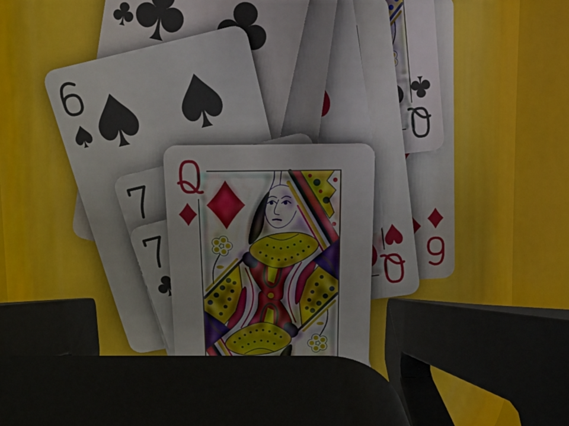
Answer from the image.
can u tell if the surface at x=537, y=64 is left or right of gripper right
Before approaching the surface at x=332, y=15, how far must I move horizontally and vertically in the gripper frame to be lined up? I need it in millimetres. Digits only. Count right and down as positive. 22, -68
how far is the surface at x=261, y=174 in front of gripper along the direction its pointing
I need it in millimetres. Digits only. 31
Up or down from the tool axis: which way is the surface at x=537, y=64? up
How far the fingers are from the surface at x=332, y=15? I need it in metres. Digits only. 0.084
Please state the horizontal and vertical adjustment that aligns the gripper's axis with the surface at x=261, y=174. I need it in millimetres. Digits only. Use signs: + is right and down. 4, -28
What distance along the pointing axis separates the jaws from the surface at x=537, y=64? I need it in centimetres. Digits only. 3.3
